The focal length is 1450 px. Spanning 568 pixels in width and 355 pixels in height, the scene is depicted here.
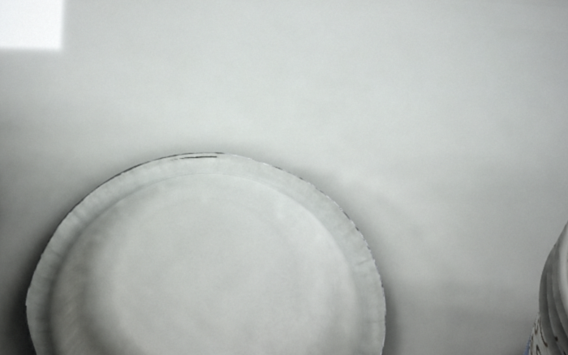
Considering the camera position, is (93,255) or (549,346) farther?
(93,255)

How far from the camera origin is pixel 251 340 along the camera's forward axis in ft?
1.901

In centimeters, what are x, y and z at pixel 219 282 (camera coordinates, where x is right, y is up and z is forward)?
(-2.6, -4.3, 58.9)

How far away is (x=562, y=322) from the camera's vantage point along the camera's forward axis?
49.2cm

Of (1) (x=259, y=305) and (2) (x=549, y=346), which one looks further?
(1) (x=259, y=305)

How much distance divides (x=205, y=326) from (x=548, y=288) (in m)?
0.145

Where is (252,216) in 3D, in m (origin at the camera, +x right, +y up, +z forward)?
(-0.013, -0.016, 0.602)

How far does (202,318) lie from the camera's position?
582 millimetres

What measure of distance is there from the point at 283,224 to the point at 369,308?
0.059m

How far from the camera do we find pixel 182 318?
0.581 meters

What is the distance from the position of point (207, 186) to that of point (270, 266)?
0.044 metres

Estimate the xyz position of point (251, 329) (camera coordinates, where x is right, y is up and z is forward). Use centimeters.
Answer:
(-1.3, -6.1, 58.1)

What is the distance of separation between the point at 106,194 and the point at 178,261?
68 mm

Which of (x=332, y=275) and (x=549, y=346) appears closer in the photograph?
(x=549, y=346)

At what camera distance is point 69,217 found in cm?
63.3

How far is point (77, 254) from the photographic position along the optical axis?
606 mm

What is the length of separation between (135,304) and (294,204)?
8.1 cm

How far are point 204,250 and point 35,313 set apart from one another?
0.261 ft

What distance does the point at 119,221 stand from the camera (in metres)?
0.598

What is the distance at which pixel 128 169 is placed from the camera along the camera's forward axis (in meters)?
0.647

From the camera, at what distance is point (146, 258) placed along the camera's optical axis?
591mm
